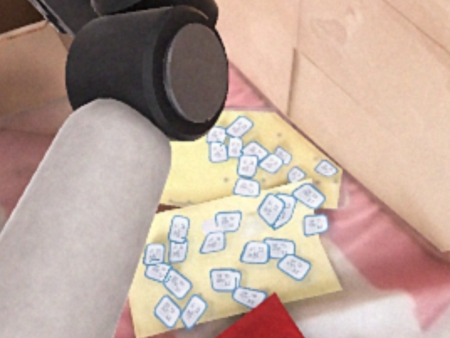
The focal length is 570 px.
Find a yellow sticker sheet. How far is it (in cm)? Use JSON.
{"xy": [287, 249], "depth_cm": 57.7}
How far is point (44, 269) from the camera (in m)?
0.207
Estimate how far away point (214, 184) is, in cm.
62.2
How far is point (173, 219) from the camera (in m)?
0.597
